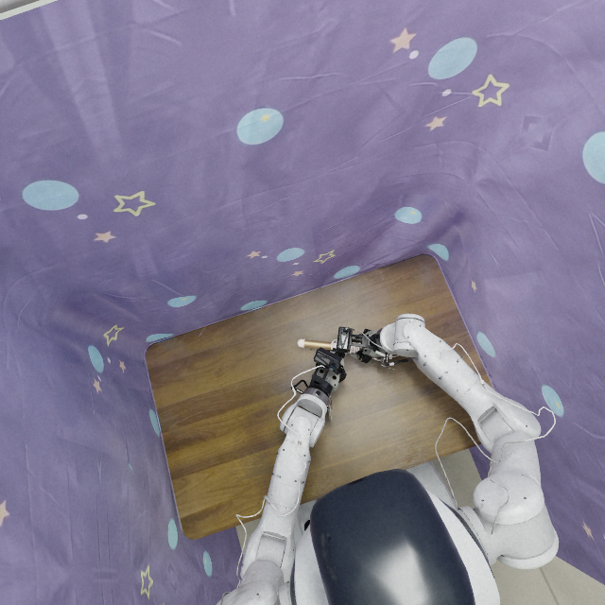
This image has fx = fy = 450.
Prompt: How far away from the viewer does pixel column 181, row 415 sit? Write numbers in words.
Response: one thousand three hundred seventy-nine millimetres

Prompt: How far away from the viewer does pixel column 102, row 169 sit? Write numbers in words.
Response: six hundred thirty-nine millimetres

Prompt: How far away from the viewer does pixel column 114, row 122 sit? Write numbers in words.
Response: five hundred seventy millimetres

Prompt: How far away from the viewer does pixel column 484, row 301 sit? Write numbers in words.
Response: one thousand one hundred twenty-four millimetres

